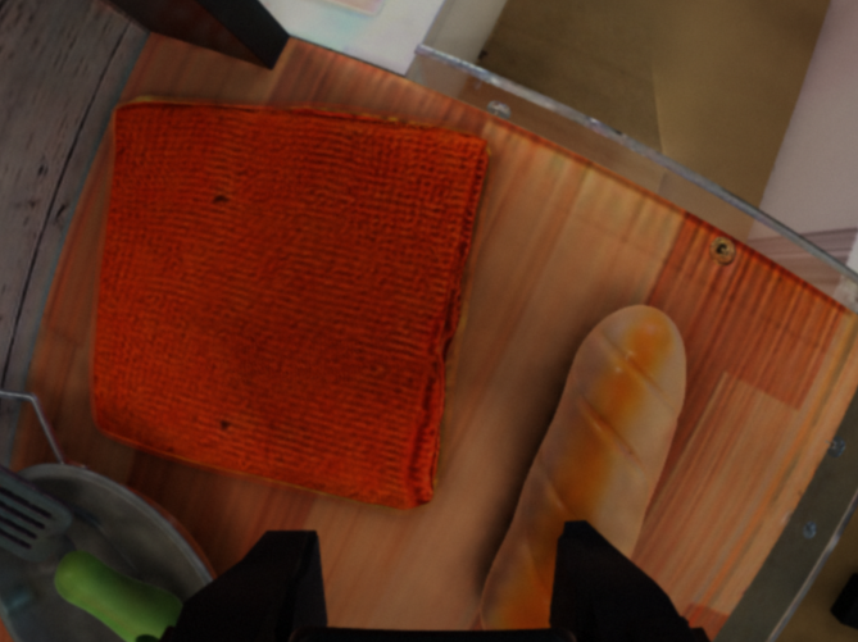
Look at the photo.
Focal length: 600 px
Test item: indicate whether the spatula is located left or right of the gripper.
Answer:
left
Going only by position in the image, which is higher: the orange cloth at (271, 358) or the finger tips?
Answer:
the orange cloth at (271, 358)
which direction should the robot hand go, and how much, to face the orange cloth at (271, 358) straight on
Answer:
left 5 cm; up 4 cm
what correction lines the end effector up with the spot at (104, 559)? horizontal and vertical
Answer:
left 12 cm; down 3 cm
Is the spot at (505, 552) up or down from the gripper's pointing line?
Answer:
down
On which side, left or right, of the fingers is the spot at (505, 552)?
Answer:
right
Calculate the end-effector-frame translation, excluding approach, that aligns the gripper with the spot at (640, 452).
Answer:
right 5 cm; up 2 cm
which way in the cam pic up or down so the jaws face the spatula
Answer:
down
